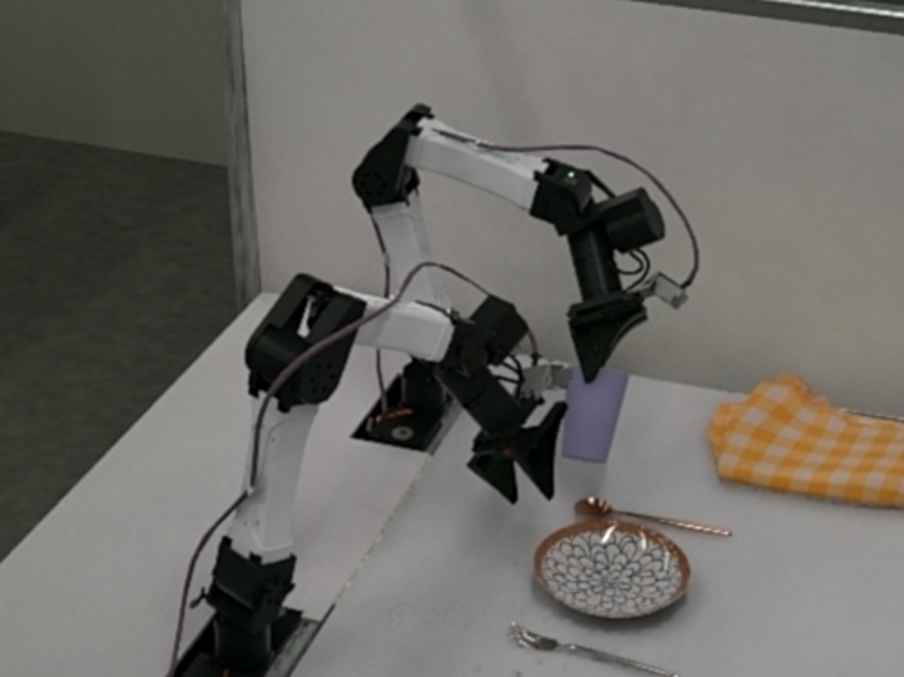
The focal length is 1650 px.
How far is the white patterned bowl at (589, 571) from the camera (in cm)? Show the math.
True size ≈ 20.0 cm
Opposite edges: (532, 568), (690, 568)
Size in pixels = 690 − 532 = 158 px
Distance = focal length × true size / size in pixels = 1650 × 20.0 / 158 = 208.9 cm
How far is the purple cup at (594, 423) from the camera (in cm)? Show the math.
True size ≈ 12.0 cm
Opposite edges: (591, 463), (598, 372)
Size in pixels = √((598 − 591)² + (463 − 372)²) = 91 px
Distance = focal length × true size / size in pixels = 1650 × 12.0 / 91 = 217.6 cm
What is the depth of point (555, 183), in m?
2.127
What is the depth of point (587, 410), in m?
2.183
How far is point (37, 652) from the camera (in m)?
1.950
